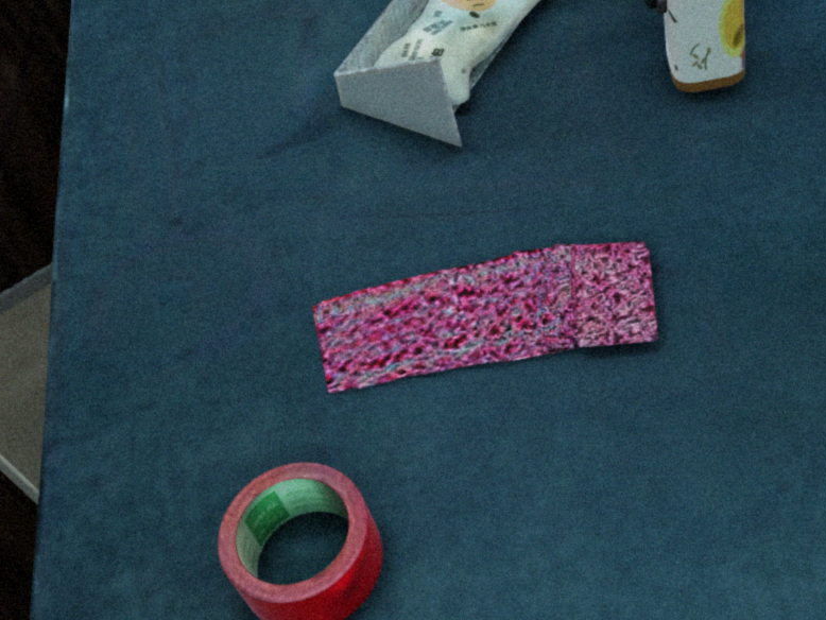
Which is further off, the pink patterned strip at (x=498, y=314) or the white snack bag at (x=467, y=39)?
white snack bag
From this photo, how wide is the pink speckled strip at (x=440, y=317) in mm?
69
